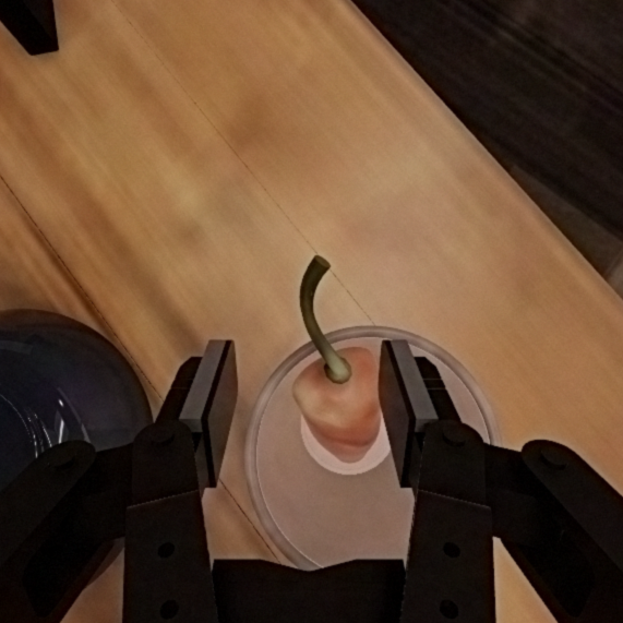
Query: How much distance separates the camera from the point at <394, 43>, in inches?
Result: 36.3
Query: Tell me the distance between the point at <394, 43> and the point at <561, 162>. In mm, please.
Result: 404
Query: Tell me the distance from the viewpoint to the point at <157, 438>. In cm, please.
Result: 9.6
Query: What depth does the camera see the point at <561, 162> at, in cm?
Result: 88.8
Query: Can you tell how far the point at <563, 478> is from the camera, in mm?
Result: 90
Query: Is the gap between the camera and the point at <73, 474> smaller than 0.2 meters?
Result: Yes.
